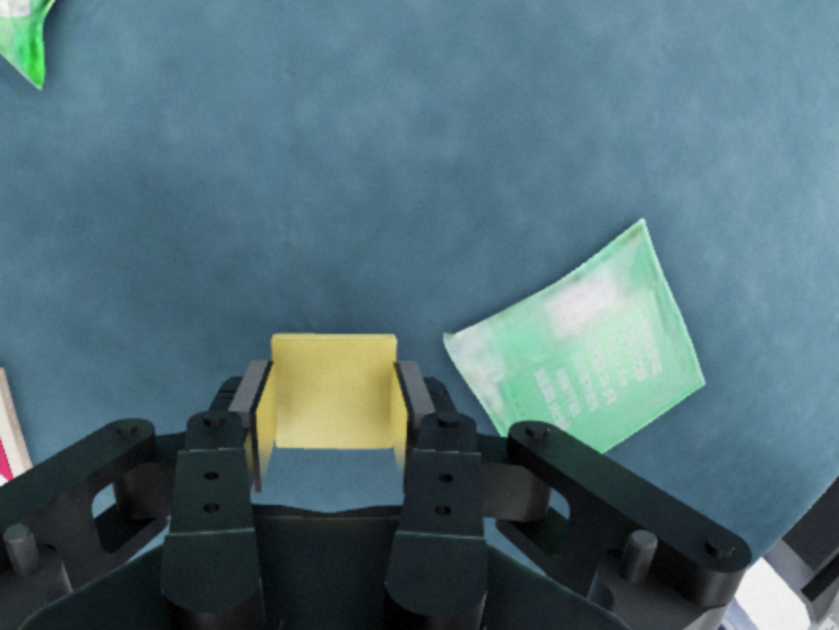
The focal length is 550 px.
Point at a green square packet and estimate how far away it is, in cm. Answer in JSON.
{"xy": [605, 312], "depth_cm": 19.7}
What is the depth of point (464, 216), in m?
0.193
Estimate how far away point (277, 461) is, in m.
0.217
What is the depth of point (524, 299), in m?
0.199
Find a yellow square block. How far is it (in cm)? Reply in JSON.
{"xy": [330, 374], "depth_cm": 15.5}
